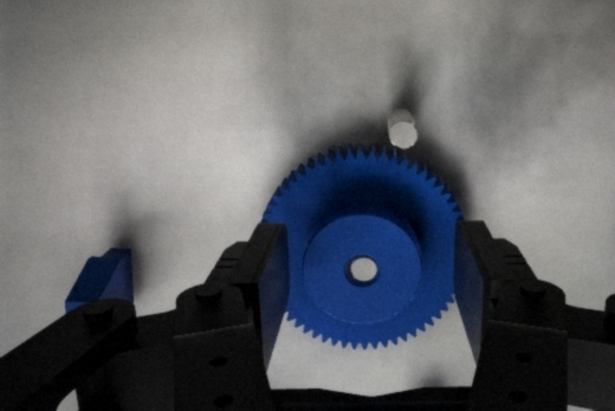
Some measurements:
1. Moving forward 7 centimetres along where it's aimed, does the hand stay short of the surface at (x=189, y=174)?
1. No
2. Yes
1
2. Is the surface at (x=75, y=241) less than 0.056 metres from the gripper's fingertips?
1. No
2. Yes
1
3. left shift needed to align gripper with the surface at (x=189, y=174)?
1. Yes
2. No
1
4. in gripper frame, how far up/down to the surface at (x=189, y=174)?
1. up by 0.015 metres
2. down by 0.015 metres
1
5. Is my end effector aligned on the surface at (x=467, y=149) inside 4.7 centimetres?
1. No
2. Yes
2
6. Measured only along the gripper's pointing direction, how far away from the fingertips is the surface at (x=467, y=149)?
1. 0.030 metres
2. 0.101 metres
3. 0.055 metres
1
